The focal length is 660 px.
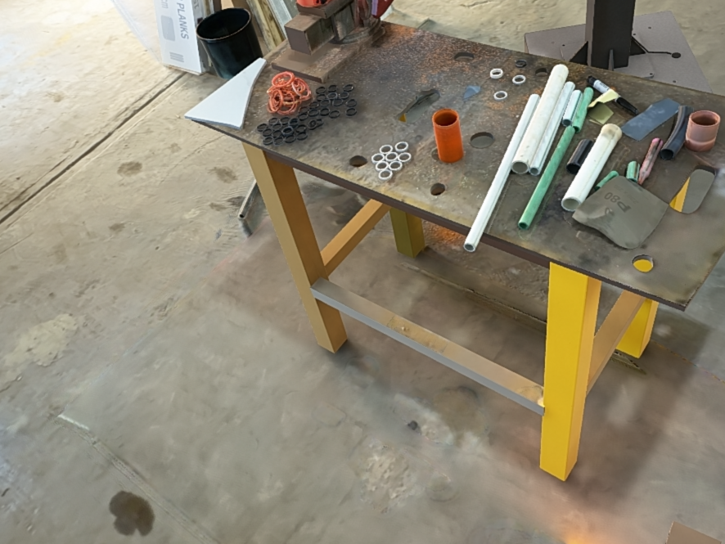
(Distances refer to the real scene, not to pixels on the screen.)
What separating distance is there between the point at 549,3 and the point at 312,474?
2.36 m

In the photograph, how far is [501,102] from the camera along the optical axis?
137.4 centimetres

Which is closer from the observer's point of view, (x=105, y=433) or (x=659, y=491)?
(x=659, y=491)

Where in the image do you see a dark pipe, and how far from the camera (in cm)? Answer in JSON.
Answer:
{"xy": [670, 154], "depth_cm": 117.8}

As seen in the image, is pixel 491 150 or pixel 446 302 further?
pixel 446 302

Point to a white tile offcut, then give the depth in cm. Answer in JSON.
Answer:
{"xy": [225, 114], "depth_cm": 154.0}

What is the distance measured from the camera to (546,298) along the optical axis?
1989 mm

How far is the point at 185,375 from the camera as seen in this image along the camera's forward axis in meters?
2.11

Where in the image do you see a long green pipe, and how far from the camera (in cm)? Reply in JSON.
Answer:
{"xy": [534, 203], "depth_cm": 114.5}

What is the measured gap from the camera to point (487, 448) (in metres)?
1.73

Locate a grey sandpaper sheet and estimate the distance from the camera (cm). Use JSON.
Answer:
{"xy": [623, 210], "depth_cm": 109.3}

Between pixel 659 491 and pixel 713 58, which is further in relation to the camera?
pixel 713 58

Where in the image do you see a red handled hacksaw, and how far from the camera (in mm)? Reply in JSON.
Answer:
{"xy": [377, 1], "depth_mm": 1502}

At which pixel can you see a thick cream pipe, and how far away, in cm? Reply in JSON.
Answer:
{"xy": [524, 156], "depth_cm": 120.6}

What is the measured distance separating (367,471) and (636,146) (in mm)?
1066

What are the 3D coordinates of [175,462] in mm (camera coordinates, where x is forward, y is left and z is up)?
(1915, 539, -551)

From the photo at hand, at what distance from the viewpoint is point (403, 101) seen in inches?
56.87

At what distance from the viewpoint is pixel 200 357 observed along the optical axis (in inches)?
84.41

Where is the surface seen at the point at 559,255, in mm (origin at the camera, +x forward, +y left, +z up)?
(1084, -326, 27)

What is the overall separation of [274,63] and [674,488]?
1412 mm

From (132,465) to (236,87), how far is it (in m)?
1.12

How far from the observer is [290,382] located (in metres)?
2.00

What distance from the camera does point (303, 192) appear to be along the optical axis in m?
2.55
